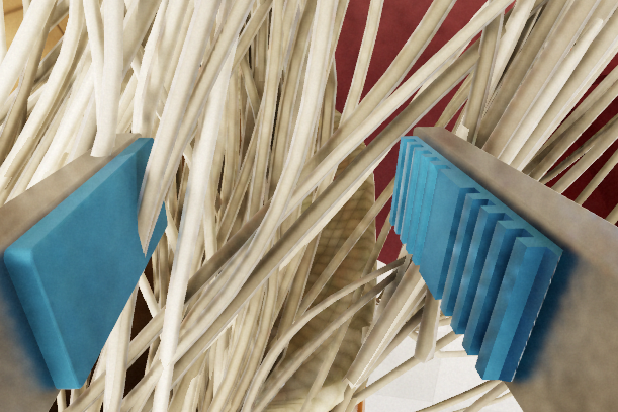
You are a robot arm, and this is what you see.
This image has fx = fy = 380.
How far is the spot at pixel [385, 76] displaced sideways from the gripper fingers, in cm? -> 2.4 cm to the right
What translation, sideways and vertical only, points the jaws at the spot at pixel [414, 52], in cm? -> 3.0 cm to the right, 2.6 cm up
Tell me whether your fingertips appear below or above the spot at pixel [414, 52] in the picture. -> below
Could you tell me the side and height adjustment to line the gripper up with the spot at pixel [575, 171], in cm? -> 7.0 cm to the right, 0.1 cm up
